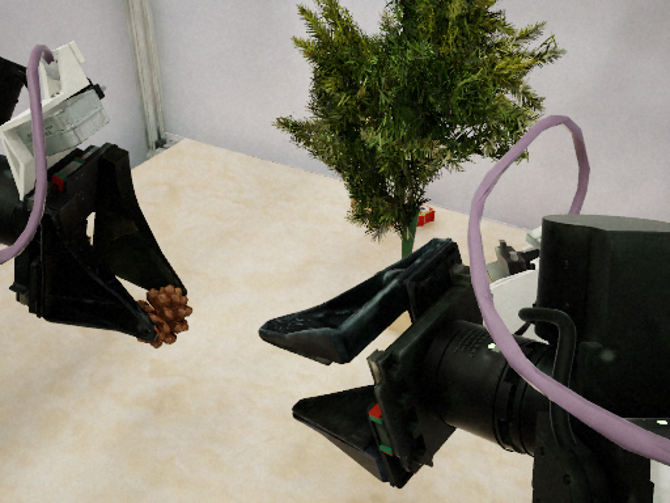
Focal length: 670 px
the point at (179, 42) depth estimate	106 cm
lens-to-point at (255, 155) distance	110 cm
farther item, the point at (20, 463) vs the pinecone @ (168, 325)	the point at (20, 463)
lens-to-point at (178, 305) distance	50 cm
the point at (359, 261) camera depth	86 cm
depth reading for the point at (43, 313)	46 cm
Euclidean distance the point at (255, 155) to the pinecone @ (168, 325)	65 cm
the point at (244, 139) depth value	110 cm
